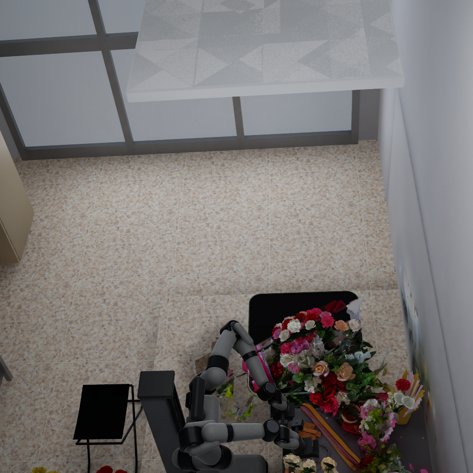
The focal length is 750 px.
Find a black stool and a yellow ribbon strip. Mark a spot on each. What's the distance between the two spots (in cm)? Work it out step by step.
Black stool: at (100, 423), depth ≈ 367.0 cm
Yellow ribbon strip: at (335, 435), depth ≈ 331.6 cm
Gap across the image ≈ 109.9 cm
Depth gap = 367.0 − 331.6 = 35.4 cm
Total distance = √(gap across the image² + depth gap²) = √(109.9² + 35.4²) = 115.5 cm
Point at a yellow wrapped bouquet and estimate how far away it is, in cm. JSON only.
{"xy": [403, 407], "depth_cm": 322.1}
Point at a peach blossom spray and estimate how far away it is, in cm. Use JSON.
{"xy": [289, 462], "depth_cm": 257.7}
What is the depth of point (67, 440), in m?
3.98
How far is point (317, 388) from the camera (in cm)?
334.8
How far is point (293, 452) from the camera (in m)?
2.73
